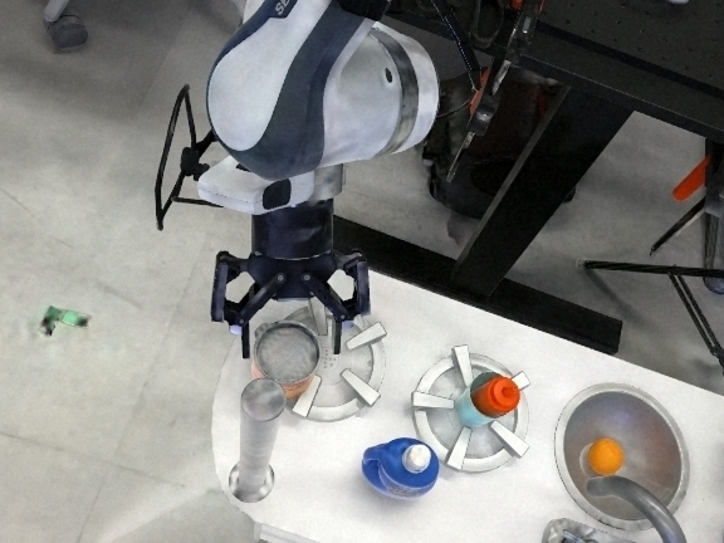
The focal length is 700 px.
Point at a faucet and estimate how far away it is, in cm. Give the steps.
Pixel: (668, 522)
Edges: (595, 477), (684, 534)
Span in pixels = √((684 - 595)² + (534 - 477)²) = 106 px
True span ≈ 9.0 cm
Distance from the camera = focal length × true span / span in pixels = 700 × 9.0 / 106 = 59.4 cm
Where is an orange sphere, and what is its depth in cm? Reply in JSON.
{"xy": [598, 455], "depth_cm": 82.0}
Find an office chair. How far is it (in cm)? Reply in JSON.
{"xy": [57, 15], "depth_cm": 131.8}
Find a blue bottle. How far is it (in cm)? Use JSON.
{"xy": [406, 485], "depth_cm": 65.0}
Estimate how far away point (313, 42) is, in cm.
41.0
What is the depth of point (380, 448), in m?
0.661
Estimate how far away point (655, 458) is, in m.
0.837
